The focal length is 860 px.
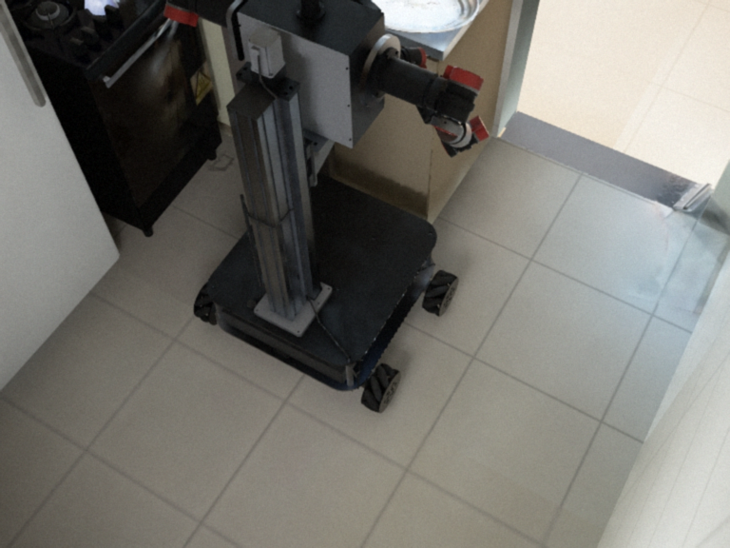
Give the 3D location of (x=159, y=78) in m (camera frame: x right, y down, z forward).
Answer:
(-0.651, -0.618, 2.729)

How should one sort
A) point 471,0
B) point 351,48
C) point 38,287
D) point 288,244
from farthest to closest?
1. point 38,287
2. point 471,0
3. point 288,244
4. point 351,48

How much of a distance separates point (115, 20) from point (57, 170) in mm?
466

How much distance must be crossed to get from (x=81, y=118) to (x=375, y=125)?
917 millimetres

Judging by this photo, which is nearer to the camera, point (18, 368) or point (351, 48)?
point (351, 48)

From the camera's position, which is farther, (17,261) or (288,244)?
(17,261)

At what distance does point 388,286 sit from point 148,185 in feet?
3.009

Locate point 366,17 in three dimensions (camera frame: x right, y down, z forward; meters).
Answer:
(0.003, -0.571, 1.922)

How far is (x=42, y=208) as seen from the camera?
2.535 m

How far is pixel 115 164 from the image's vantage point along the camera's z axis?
2.763 m

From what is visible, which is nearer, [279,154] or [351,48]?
[351,48]

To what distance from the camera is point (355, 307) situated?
102.63 inches

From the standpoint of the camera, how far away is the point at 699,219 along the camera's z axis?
314.0 centimetres

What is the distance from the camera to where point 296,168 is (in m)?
2.061

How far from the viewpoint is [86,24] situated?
248.8 cm

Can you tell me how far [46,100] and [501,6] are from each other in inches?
55.45

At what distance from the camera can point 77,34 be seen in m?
2.465

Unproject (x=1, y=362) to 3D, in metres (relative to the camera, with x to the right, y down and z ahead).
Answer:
(-1.128, 0.273, 2.678)

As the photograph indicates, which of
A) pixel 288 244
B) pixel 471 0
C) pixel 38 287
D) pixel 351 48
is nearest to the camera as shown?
pixel 351 48

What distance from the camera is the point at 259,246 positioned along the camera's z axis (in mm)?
2296

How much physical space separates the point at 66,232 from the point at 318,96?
1.095 meters

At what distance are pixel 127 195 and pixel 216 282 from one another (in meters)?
0.503

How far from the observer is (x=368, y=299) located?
262.2cm
